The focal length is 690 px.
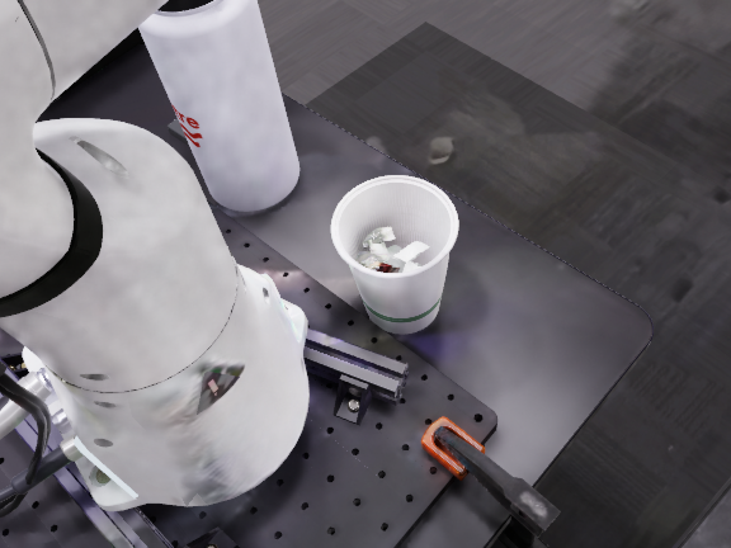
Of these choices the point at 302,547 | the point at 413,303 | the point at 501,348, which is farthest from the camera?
the point at 501,348

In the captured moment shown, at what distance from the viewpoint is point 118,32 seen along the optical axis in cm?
23.1

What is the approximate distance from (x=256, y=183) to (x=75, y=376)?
322 mm

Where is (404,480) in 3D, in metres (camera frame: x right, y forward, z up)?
(0.027, 0.484, -0.144)

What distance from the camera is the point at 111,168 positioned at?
0.938ft

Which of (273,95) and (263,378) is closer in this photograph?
(263,378)

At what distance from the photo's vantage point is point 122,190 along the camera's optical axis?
0.275m

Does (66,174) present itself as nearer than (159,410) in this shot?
Yes

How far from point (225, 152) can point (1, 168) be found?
381 mm

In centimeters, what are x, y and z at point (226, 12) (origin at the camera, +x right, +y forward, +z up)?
(-9.8, 48.7, 18.5)

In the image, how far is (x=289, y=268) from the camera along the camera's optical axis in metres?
0.595

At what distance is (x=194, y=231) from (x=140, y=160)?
3.7 cm

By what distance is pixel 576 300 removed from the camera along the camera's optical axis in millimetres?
567

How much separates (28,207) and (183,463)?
0.231 metres

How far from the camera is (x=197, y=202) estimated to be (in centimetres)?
30.6

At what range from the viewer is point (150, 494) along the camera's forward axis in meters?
0.435

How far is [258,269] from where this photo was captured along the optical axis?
0.598 metres
